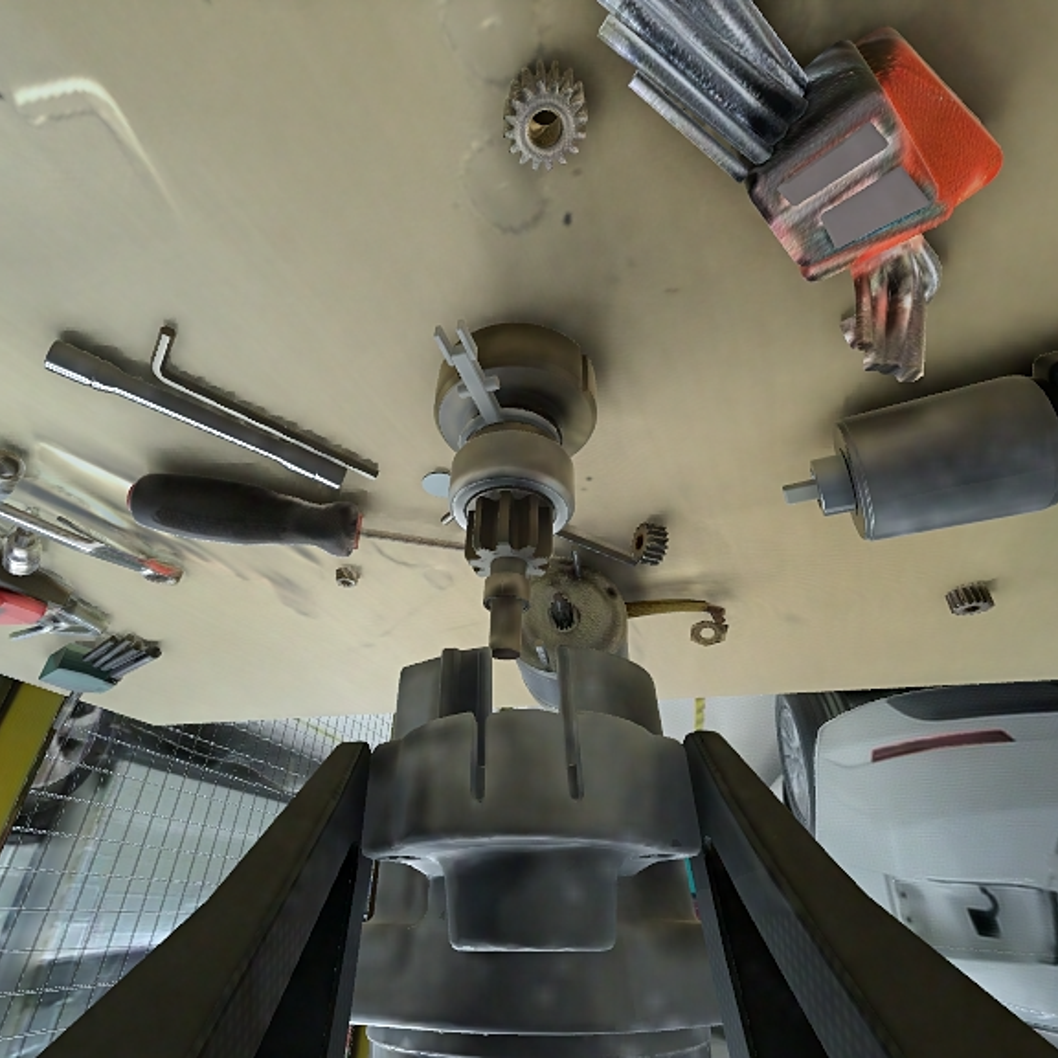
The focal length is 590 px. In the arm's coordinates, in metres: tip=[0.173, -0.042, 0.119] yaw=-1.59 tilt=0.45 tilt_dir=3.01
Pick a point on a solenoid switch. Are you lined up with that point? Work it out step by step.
Solenoid switch: at (921, 461)
Spot straight below the gripper: (536, 241)
Gap right in the picture ≈ 0.133 m
Gap up in the picture ≈ -0.059 m
Picture right, in the arm's axes = (cos(yaw), sin(yaw)) = (cos(-1.59), sin(-1.59)) = (-0.019, -1.000)
Picture up, in the arm's axes = (-sin(yaw), cos(yaw)) = (1.000, -0.019)
Move = gap right × picture right + gap up × picture up = 0.133 × (-0.019, -1.000) + (-0.059) × (1.000, -0.019) = (-0.062, -0.132) m
Target = tip + move = (0.173, -0.042) + (-0.062, -0.132) = (0.111, -0.174) m
Distance to move = √((-0.062)² + (-0.132)²) = 0.146 m
Lined up (within 0.02 m)? 0.146 ≥ 0.02, so no
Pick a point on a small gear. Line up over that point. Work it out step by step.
Small gear: at (535, 94)
Spot straight below the gripper: (536, 241)
Gap right in the picture ≈ -0.001 m
Gap up in the picture ≈ 0.044 m
Picture right, in the arm's axes = (cos(yaw), sin(yaw)) = (cos(-1.59), sin(-1.59)) = (-0.019, -1.000)
Picture up, in the arm's axes = (-sin(yaw), cos(yaw)) = (1.000, -0.019)
Move = gap right × picture right + gap up × picture up = -0.001 × (-0.019, -1.000) + 0.044 × (1.000, -0.019) = (0.044, 0.000) m
Target = tip + move = (0.173, -0.042) + (0.044, 0.000) = (0.217, -0.042) m
Distance to move = √(0.044² + 0.000²) = 0.044 m
Lined up to begin with (within 0.02 m)? 0.044 ≥ 0.02, so no
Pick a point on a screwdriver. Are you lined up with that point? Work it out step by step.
Screwdriver: at (160, 504)
Spot straight below the gripper: (536, 241)
Gap right in the picture ≈ -0.173 m
Gap up in the picture ≈ -0.110 m
Picture right, in the arm's axes = (cos(yaw), sin(yaw)) = (cos(-1.59), sin(-1.59)) = (-0.019, -1.000)
Picture up, in the arm's axes = (-sin(yaw), cos(yaw)) = (1.000, -0.019)
Move = gap right × picture right + gap up × picture up = -0.173 × (-0.019, -1.000) + (-0.110) × (1.000, -0.019) = (-0.107, 0.175) m
Target = tip + move = (0.173, -0.042) + (-0.107, 0.175) = (0.066, 0.133) m
Distance to move = √((-0.107)² + 0.175²) = 0.205 m
Lined up (within 0.02 m)? 0.205 ≥ 0.02, so no
